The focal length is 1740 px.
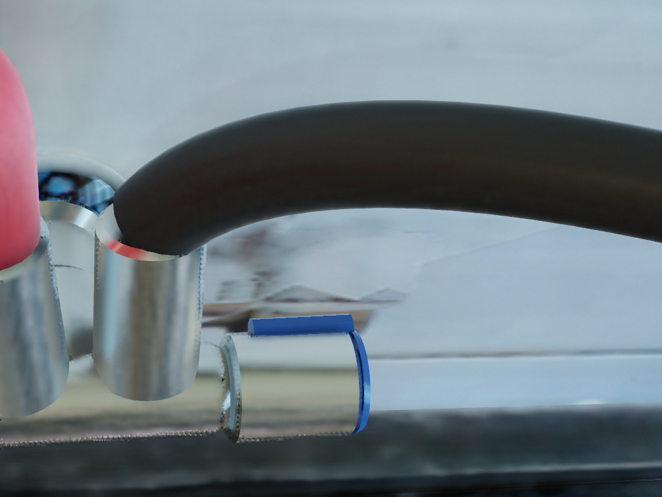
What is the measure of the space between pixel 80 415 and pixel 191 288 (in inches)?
1.54

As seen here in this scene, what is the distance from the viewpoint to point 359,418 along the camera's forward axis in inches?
15.60

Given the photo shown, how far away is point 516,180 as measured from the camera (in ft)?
1.042

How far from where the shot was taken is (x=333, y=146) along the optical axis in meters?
0.326

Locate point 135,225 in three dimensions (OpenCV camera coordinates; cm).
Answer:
(-3.9, -0.5, 34.8)

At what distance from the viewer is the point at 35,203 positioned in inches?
12.80

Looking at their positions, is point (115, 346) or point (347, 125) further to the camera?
point (115, 346)

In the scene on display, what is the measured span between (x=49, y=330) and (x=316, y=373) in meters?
0.061

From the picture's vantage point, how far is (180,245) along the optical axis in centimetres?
34.9

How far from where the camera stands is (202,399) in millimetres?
379

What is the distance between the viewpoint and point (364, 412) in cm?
38.7

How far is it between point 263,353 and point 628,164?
0.343ft

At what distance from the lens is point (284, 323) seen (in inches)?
15.35

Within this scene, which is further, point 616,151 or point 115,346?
point 115,346

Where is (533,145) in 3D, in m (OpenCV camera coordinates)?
(0.037, -0.019, 0.317)

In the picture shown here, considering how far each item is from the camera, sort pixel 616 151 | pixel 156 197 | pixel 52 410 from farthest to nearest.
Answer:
pixel 52 410 > pixel 156 197 > pixel 616 151
